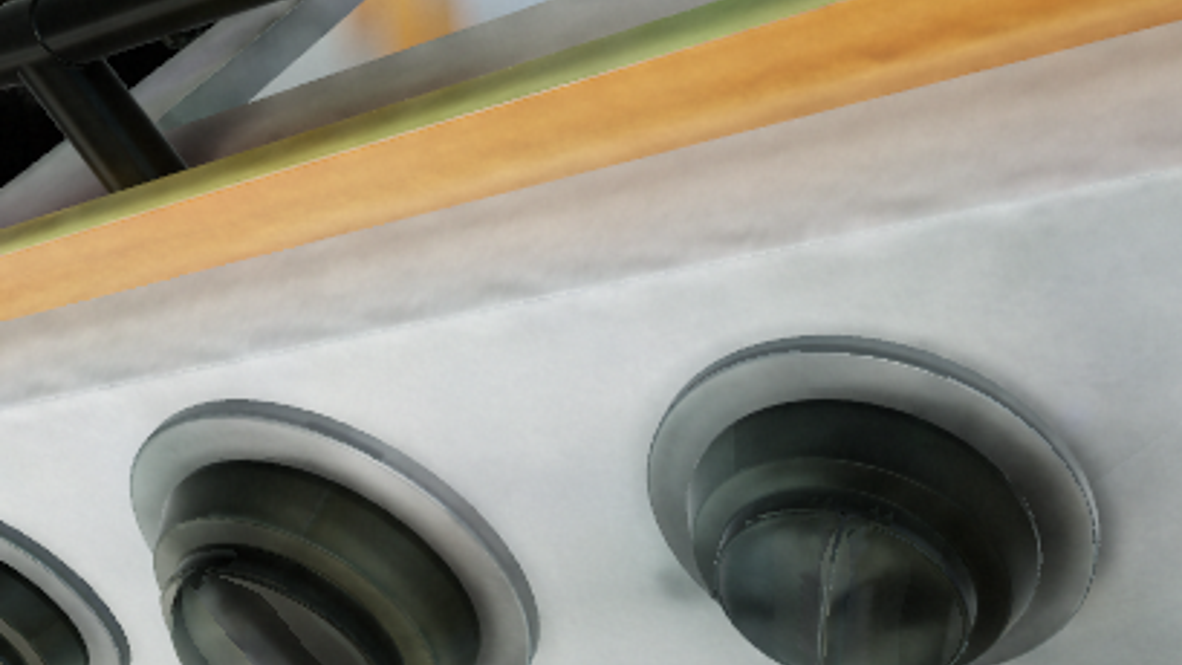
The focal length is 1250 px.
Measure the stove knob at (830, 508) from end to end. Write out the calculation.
Actual size ≈ 3.6 cm
Endpoints: (744, 416), (972, 661)
Apparent size = √((972 − 744)² + (661 − 416)²) = 335 px
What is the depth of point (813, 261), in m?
0.119
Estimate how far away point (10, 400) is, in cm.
17.5
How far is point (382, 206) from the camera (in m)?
0.149
